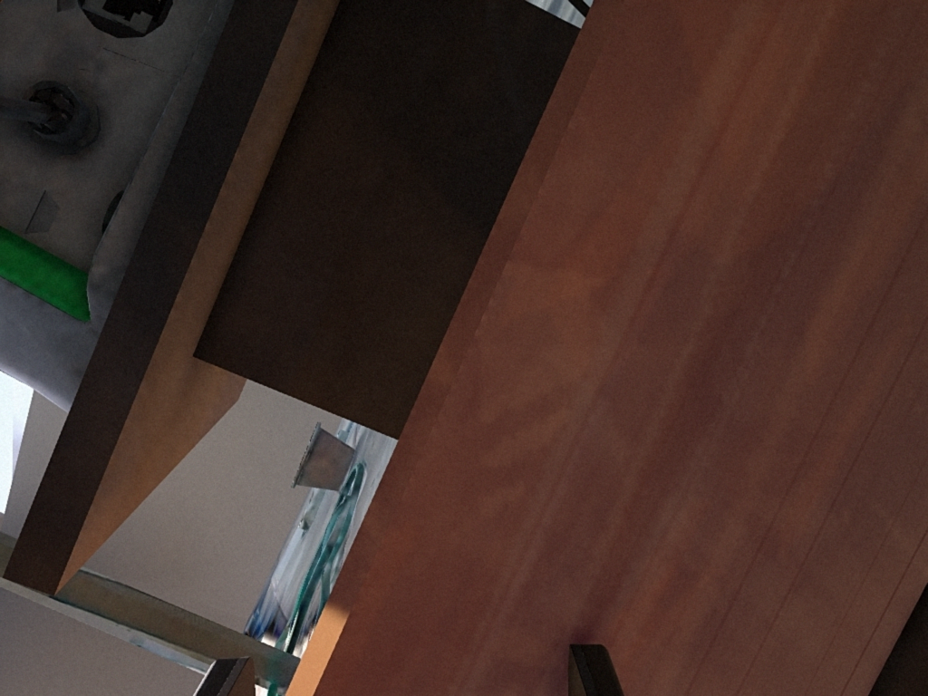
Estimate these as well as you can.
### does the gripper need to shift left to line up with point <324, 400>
yep

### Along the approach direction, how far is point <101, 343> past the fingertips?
2.5 centimeters

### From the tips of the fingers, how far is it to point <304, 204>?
13.1 centimeters

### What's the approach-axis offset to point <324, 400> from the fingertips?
7.8 centimeters

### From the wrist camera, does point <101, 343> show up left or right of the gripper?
left

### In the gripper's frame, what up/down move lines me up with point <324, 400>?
4.6 centimeters up

